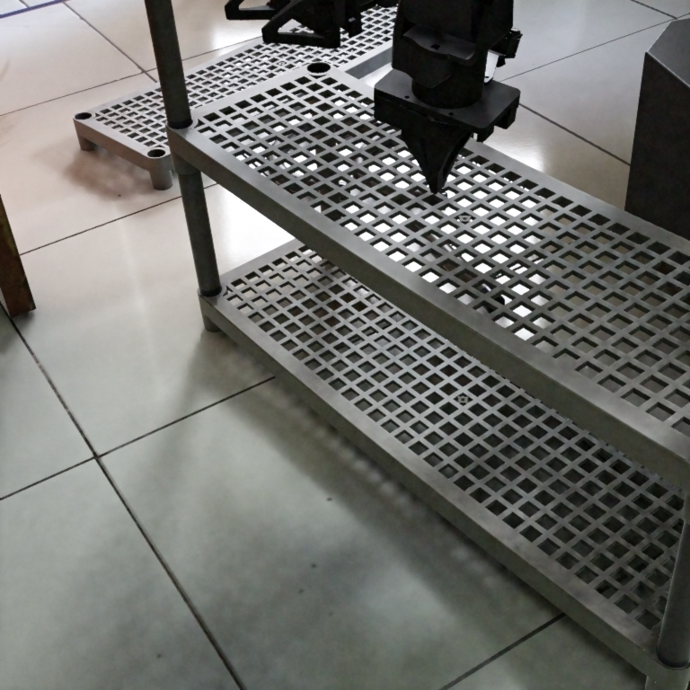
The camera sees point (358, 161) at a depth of 140 centimetres.
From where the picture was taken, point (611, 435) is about 68 centimetres away.
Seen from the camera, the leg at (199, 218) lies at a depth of 108 centimetres.
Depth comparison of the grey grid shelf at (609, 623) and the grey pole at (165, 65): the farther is the grey pole.
